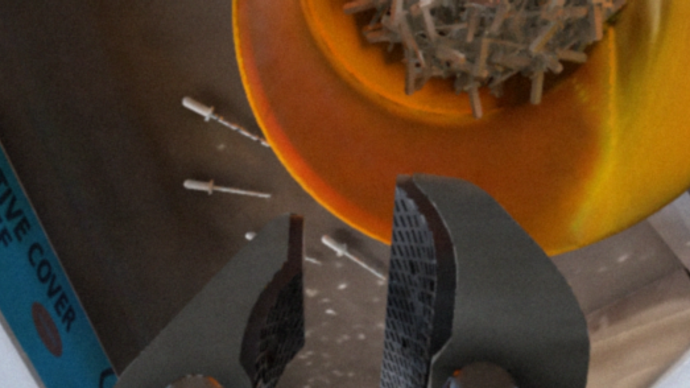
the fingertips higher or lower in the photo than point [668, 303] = Higher.
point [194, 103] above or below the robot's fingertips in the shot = Above.
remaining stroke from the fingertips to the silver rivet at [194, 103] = 114 mm.
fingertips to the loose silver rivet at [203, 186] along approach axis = 108 mm.
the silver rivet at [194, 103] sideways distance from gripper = Left 60 mm.
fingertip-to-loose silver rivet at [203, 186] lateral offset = Left 60 mm.
